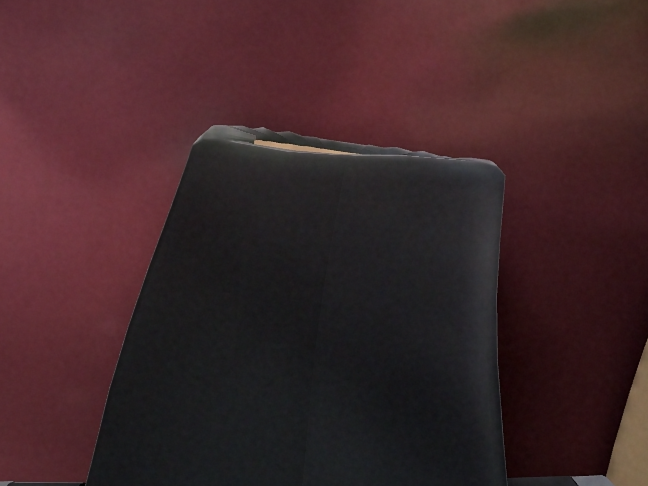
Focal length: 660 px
distance from camera to the spot at pixel (x=197, y=308), in inches? Round it.
3
distance from camera to the spot at pixel (x=235, y=374), in inches? Round it.
3
Guess how far the spot at pixel (x=275, y=404) is from the lens. Give it in inches. Round it.
3
Estimate the camera's range to the spot at pixel (x=379, y=373). Give it in inches. Round it.
3
Is the spot at pixel (x=158, y=331) more distant from the camera than 6 inches? Reply YES or NO.
NO
How far away does the spot at pixel (x=310, y=420) sit from the point where this was shot, in inches? Round it.
3
